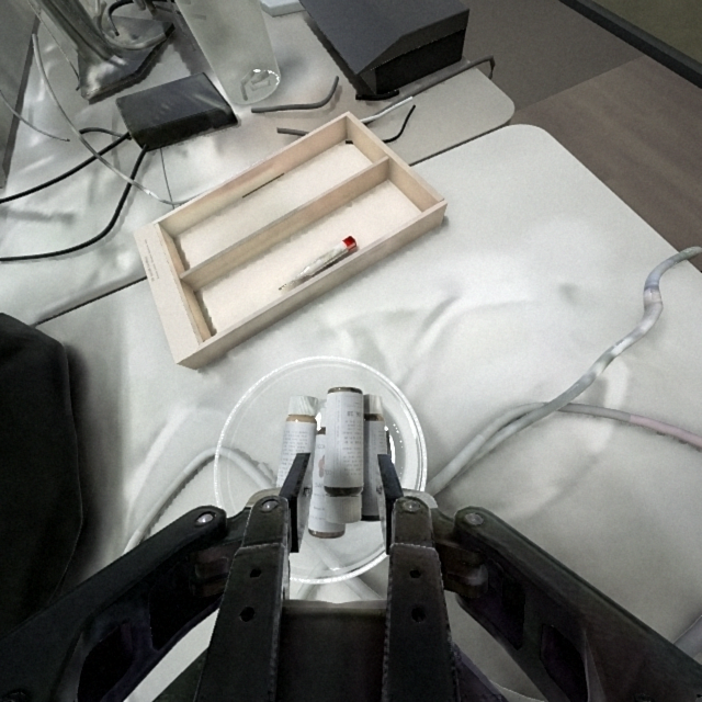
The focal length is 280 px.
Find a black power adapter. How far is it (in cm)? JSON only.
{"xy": [165, 110], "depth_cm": 40.1}
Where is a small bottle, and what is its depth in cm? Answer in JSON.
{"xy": [338, 457], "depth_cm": 16.1}
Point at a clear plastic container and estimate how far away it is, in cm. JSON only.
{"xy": [233, 23], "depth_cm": 33.7}
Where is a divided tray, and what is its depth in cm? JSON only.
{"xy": [210, 286], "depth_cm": 30.6}
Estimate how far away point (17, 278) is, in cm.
36.8
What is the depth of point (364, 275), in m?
0.28
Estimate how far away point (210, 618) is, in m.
0.20
